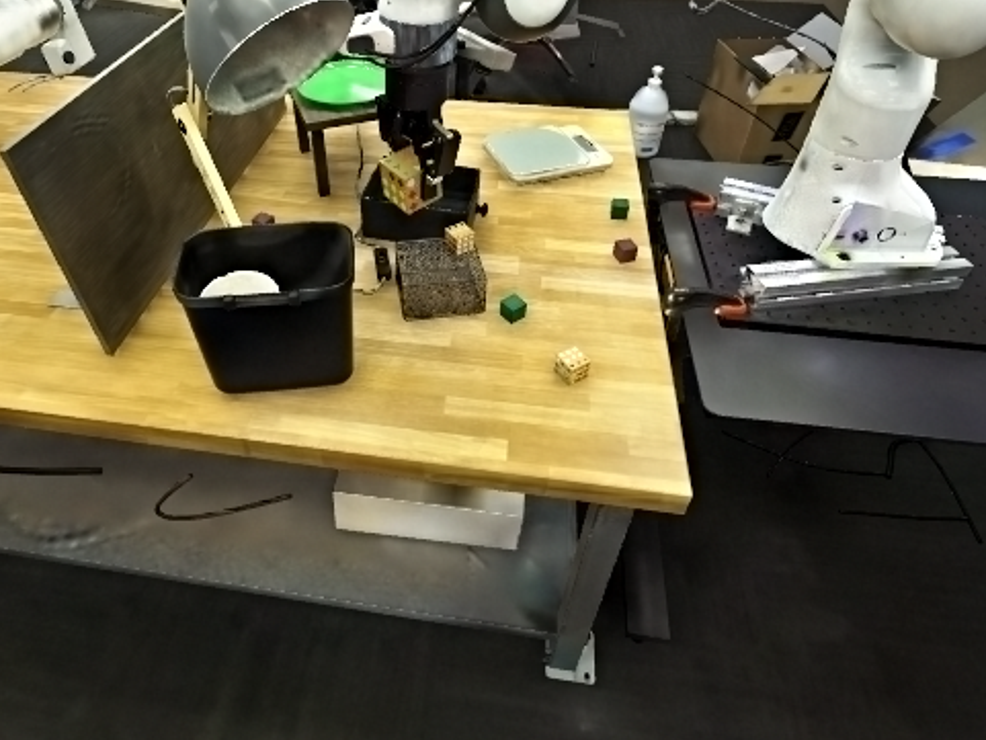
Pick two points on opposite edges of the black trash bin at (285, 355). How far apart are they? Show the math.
Physical size ≈ 17.5 cm
Opposite edges: (184, 312), (352, 302)
Apparent size = √((352 - 184)² + (312 - 302)²) = 168 px
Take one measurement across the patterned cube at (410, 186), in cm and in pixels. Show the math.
Physical size ≈ 7.7 cm
Opposite edges: (392, 153), (422, 206)
Apparent size = √((422 - 392)² + (206 - 153)²) = 61 px
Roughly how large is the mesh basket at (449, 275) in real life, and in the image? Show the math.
Physical size ≈ 11.9 cm
Opposite edges: (395, 282), (484, 272)
Apparent size = √((484 - 395)² + (282 - 272)²) = 90 px
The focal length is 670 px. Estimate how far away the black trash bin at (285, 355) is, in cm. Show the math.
Depth = focal length × physical size / apparent size = 670 × 17.5 / 168 = 69.8 cm
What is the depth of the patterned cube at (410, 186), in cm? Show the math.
Depth = focal length × physical size / apparent size = 670 × 7.7 / 61 = 84.6 cm
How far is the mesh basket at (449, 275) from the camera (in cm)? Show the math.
Depth = focal length × physical size / apparent size = 670 × 11.9 / 90 = 88.6 cm
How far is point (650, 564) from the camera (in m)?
1.287
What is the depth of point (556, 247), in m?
1.022
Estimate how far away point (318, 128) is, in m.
1.039
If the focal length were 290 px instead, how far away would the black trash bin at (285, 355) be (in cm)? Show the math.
Depth = focal length × physical size / apparent size = 290 × 17.5 / 168 = 30.2 cm
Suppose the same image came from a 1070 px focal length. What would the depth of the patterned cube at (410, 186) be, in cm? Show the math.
Depth = focal length × physical size / apparent size = 1070 × 7.7 / 61 = 135.1 cm
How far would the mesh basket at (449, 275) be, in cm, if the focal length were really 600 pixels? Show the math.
Depth = focal length × physical size / apparent size = 600 × 11.9 / 90 = 79.3 cm
